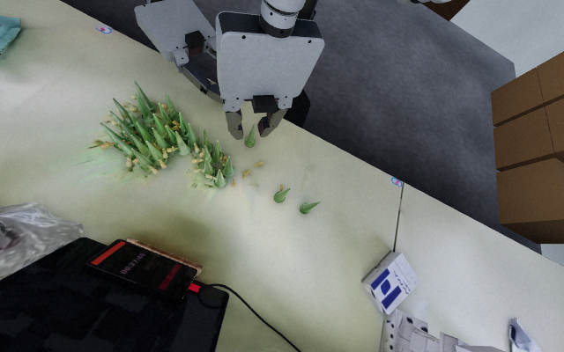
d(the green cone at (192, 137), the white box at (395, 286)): 636 millimetres
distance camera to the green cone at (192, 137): 484 millimetres
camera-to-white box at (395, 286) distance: 521 millimetres
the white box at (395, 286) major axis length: 144 millimetres
